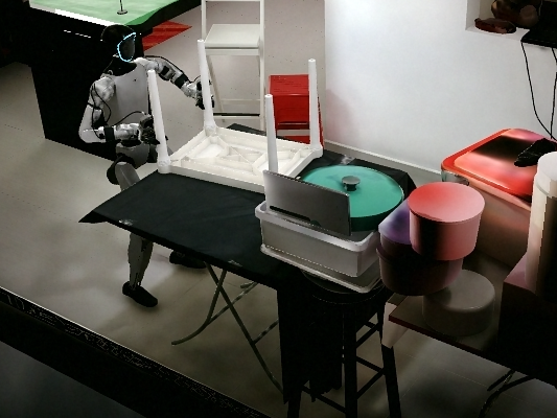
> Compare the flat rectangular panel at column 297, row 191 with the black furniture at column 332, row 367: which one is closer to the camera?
flat rectangular panel
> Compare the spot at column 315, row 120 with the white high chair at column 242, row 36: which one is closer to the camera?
spot at column 315, row 120
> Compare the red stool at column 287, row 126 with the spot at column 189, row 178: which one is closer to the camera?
spot at column 189, row 178
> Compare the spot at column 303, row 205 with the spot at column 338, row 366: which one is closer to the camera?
spot at column 303, row 205
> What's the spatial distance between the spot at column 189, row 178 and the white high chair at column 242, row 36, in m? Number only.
1.78
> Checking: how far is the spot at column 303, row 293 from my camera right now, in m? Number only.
3.22
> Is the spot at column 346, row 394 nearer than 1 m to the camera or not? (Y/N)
N.
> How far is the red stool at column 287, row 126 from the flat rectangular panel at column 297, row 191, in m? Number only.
2.72
